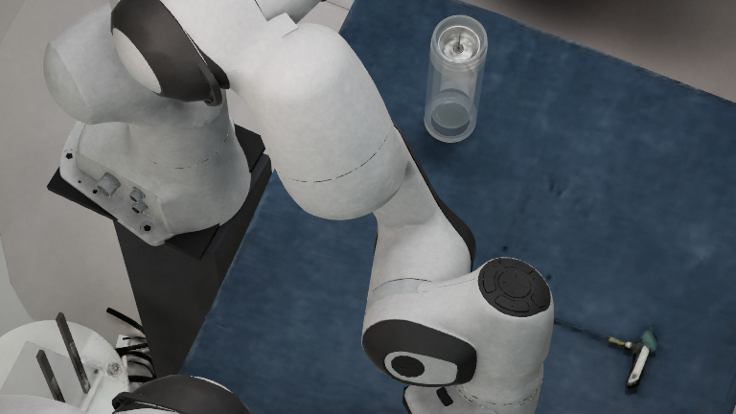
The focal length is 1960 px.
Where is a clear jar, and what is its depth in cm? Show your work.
Position in the image: (442, 114)
Opposite edges: (427, 75), (481, 81)
Apparent span = sqrt((481 - 427)**2 + (81 - 75)**2) = 54 px
Real span ~ 6.2 cm
Distance from the camera = focal length * real span / apparent span = 1960 * 6.2 / 54 = 225.0 cm
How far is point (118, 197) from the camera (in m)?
2.27
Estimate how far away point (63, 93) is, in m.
1.94
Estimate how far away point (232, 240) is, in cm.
231.0
